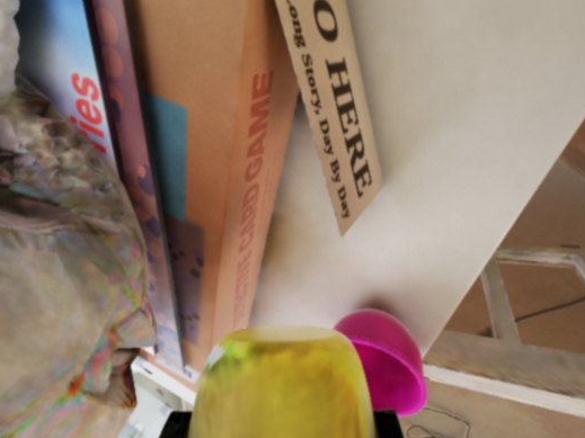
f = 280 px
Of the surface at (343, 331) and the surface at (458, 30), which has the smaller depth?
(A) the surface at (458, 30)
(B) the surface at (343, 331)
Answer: (A) the surface at (458, 30)
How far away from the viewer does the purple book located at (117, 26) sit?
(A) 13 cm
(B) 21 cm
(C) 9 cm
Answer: (C) 9 cm
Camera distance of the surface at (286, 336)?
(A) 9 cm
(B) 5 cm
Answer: (A) 9 cm
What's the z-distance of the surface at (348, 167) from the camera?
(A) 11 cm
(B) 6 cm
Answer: (A) 11 cm
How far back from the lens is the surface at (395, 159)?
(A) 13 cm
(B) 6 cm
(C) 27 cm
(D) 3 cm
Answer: (A) 13 cm
